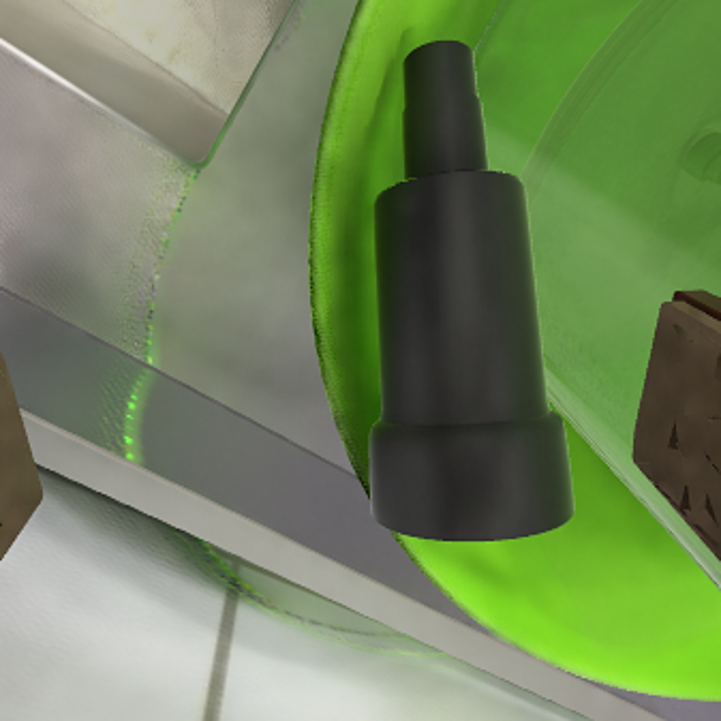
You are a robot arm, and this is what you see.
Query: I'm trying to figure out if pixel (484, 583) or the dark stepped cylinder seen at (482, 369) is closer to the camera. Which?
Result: the dark stepped cylinder seen at (482, 369)
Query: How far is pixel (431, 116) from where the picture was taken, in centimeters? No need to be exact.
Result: approximately 13 cm
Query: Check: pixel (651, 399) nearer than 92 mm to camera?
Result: yes
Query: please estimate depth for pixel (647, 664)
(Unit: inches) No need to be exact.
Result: approximately 8 in
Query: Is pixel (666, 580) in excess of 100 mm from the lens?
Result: yes
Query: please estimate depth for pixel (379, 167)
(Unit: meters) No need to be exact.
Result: approximately 0.17 m
